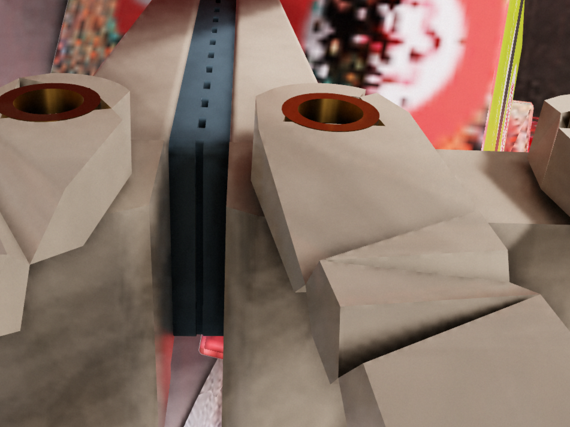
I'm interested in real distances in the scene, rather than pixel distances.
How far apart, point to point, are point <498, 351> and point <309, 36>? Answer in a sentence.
The estimated distance from point <309, 36> to point <498, 351> is 14.5 centimetres.

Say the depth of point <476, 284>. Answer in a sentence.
The picture puts point <476, 284> at a depth of 3.0 centimetres.

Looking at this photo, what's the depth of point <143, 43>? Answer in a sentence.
Point <143, 43> is at a depth of 6.9 centimetres.

